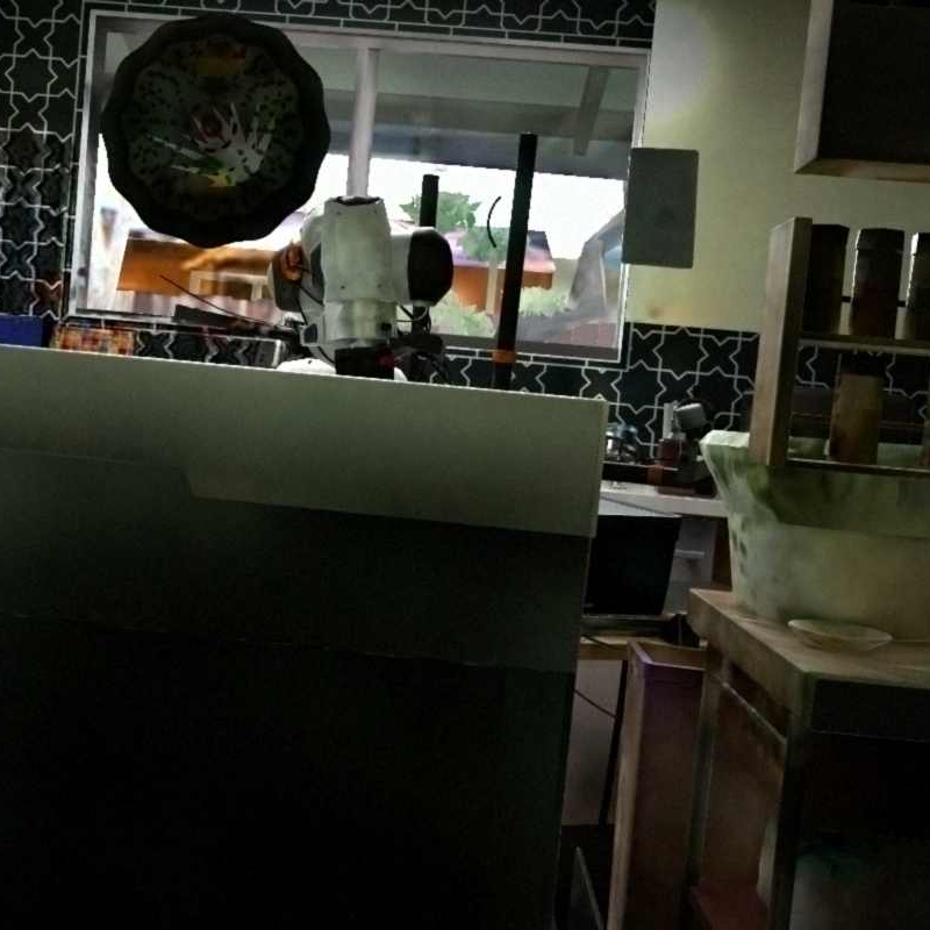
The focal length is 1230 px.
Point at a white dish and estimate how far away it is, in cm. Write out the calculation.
Pixel: (843, 632)
Endpoints: (793, 629), (886, 642)
Span in the image = √((886 − 793)² + (642 − 629)²) = 94 px
Actual span ≈ 9.3 cm
Distance from the camera = focal length × actual span / span in the image = 1230 × 9.3 / 94 = 121.7 cm
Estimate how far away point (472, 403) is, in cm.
121.4
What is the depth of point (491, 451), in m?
1.215
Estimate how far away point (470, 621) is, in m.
1.227
